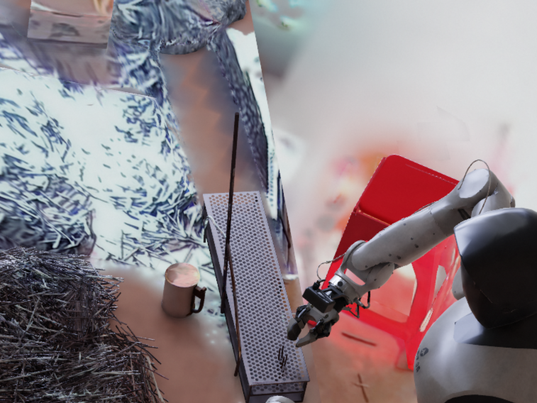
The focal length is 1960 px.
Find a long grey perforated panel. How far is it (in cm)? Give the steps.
Pixel: (250, 340)
Endpoints: (214, 271), (276, 255)
Size in pixels = √((276 − 214)² + (271 − 255)²) = 64 px
Actual size ≈ 16.3 cm
Distance = focal length × actual size / size in pixels = 1960 × 16.3 / 64 = 499.2 cm
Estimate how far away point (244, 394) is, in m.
4.543
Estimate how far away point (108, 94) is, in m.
5.167
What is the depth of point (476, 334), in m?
3.853
